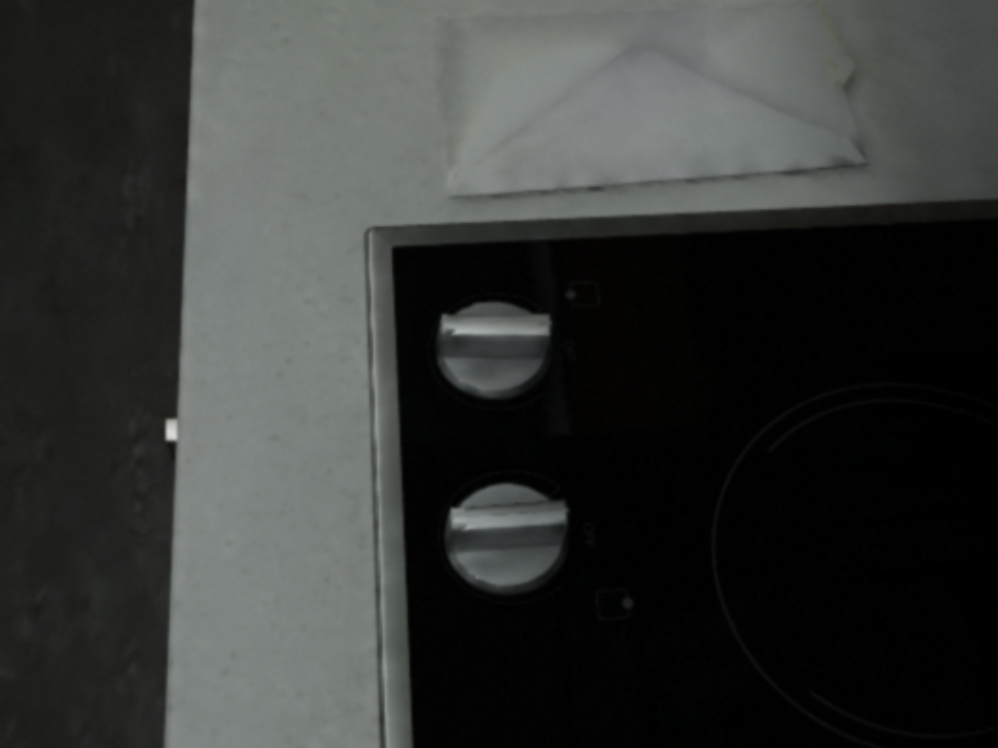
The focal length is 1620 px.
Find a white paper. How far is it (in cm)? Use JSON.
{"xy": [614, 128], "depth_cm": 64.5}
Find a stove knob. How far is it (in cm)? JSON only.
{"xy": [475, 347], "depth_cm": 57.2}
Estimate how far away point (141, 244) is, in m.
1.669
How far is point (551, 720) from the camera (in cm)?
51.5
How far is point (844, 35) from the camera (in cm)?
69.0
